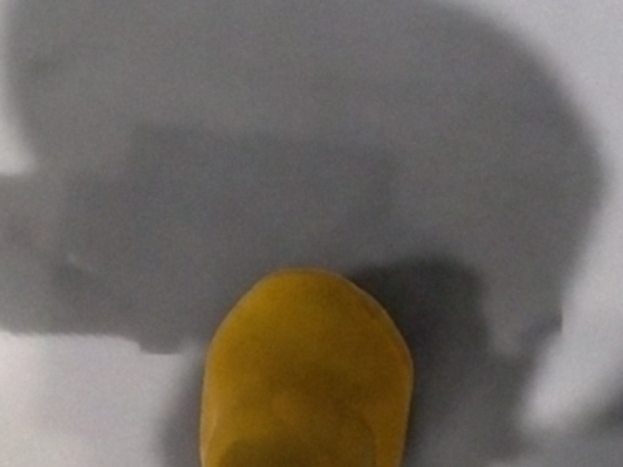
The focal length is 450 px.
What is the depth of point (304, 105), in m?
0.165
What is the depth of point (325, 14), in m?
0.164
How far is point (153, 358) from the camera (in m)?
0.171
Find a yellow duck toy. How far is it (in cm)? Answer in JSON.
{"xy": [300, 456], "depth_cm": 10.2}
